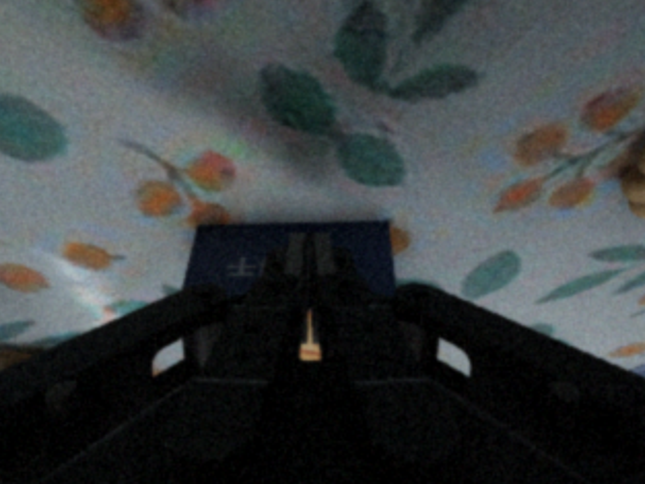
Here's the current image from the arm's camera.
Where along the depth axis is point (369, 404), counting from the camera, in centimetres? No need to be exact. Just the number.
6
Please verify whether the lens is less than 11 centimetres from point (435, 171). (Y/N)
N
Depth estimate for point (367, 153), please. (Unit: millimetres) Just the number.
177
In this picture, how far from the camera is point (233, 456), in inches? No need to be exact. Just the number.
2
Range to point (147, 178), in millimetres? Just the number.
181
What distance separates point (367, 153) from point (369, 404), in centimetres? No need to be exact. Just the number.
13
